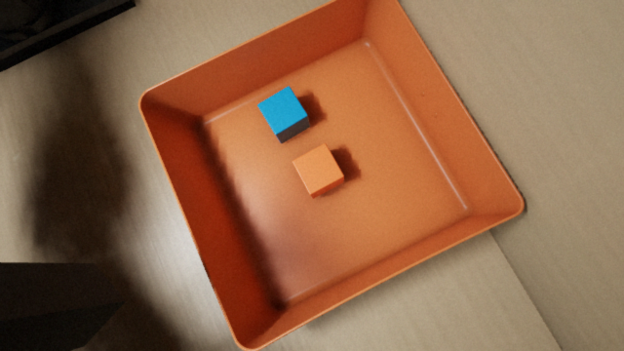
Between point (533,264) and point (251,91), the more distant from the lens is point (251,91).
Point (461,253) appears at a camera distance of 249 millimeters.
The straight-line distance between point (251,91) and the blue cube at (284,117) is 54 millimeters.
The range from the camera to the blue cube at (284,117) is 245 millimeters.
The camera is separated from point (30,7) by 276 millimeters.
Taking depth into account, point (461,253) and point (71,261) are 327 millimeters apart.
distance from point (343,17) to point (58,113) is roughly 278 millimeters
